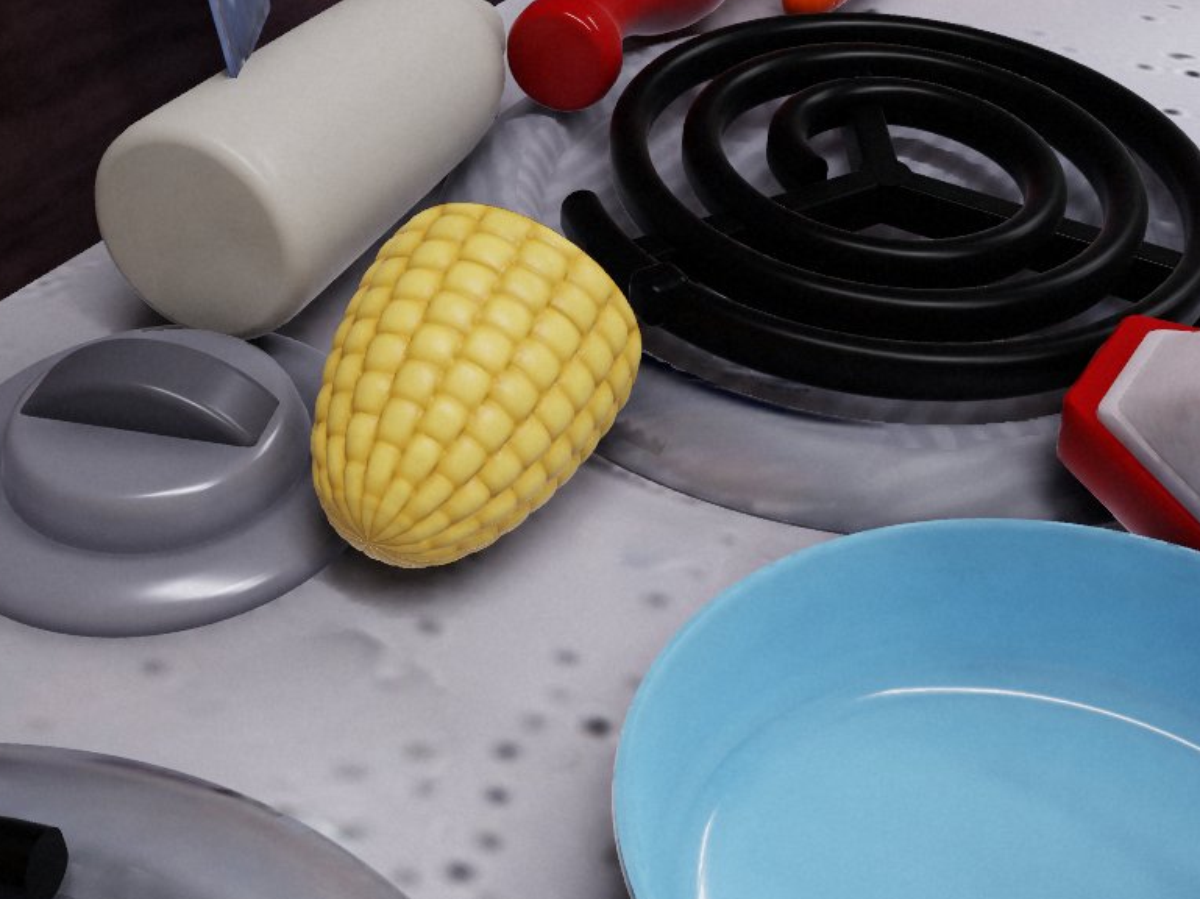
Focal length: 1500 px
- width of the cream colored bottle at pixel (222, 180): 31 millimeters
